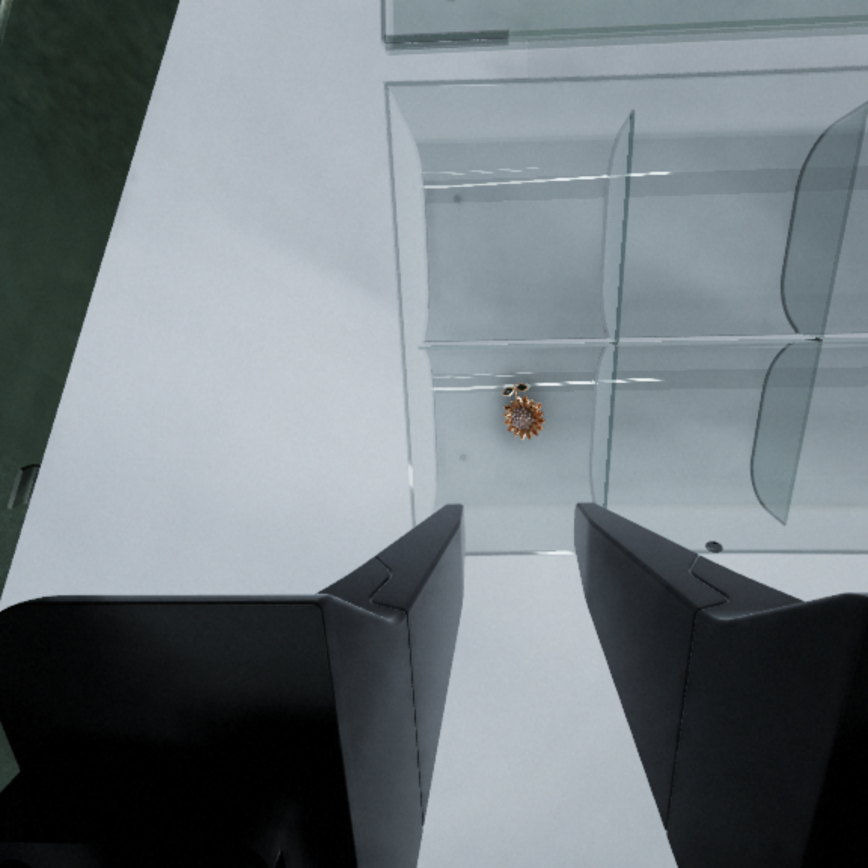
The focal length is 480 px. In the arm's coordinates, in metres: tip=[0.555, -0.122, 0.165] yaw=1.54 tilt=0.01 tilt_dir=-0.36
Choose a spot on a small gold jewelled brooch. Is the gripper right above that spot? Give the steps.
Small gold jewelled brooch: at (525, 418)
Spot straight below the gripper: (506, 436)
Gap right in the image ≈ 0.007 m
Gap up in the image ≈ 0.009 m
Image right, in the arm's axes = (cos(yaw), sin(yaw)) = (cos(1.54), sin(1.54)) = (0.031, 1.000)
Image up, in the arm's axes = (-sin(yaw), cos(yaw)) = (-1.000, 0.031)
Move = gap right × image right + gap up × image up = 0.007 × (0.031, 1.000) + 0.009 × (-1.000, 0.031) = (-0.009, 0.007) m
Target = tip + move = (0.555, -0.122) + (-0.009, 0.007) = (0.546, -0.115) m
Distance to move = √((-0.009)² + 0.007²) = 0.011 m
Lined up (within 0.02 m)? 0.011 < 0.02, so yes
